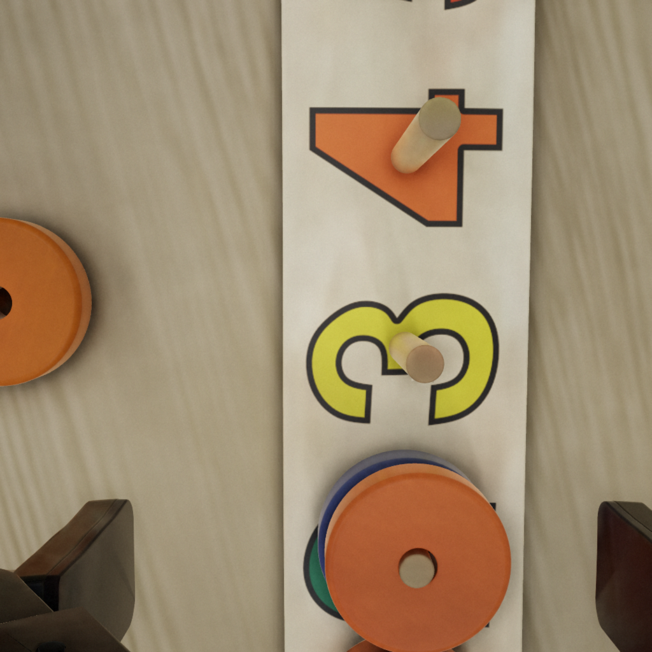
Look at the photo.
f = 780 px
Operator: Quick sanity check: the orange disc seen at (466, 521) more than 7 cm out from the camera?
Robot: yep
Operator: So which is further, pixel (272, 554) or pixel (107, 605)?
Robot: Pixel (272, 554) lies farther out.
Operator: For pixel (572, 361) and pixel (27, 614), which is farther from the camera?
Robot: Pixel (572, 361) sits farther back.
